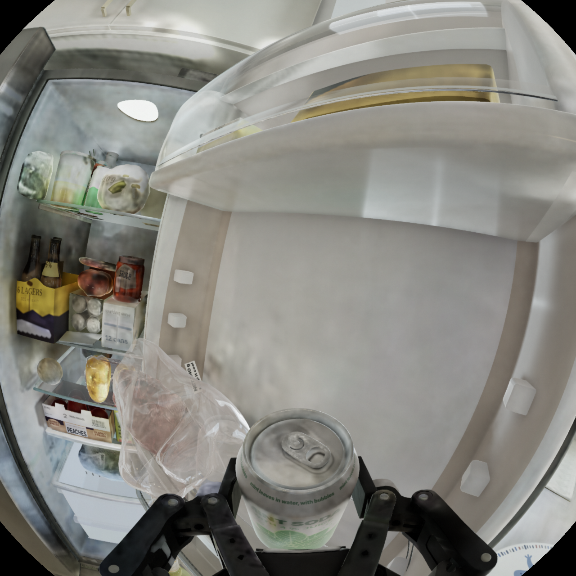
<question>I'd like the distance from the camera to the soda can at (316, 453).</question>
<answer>around 10.6 cm</answer>
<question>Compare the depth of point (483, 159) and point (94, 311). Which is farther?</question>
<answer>point (94, 311)</answer>
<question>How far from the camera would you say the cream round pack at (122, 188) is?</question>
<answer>around 44.7 cm</answer>
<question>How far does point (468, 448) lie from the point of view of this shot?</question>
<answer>around 13.9 cm</answer>
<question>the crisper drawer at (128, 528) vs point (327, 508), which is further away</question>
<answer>the crisper drawer at (128, 528)</answer>
